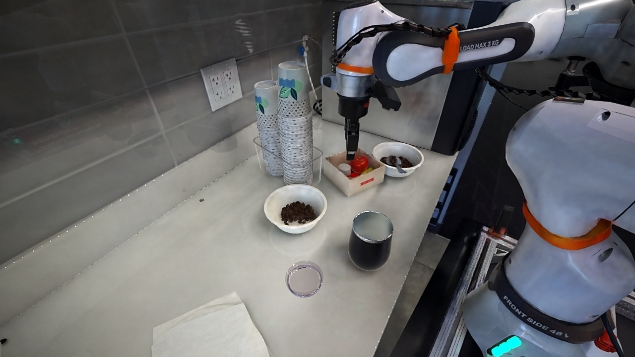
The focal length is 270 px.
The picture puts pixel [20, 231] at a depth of 47 centimeters.
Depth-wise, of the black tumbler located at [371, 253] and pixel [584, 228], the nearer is pixel [584, 228].
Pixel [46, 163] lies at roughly 47 centimeters from the camera.
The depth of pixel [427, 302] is 56 centimeters.
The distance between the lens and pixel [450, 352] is 45 centimeters.
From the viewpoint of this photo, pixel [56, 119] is 47 centimeters away.
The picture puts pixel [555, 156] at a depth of 28 centimeters.
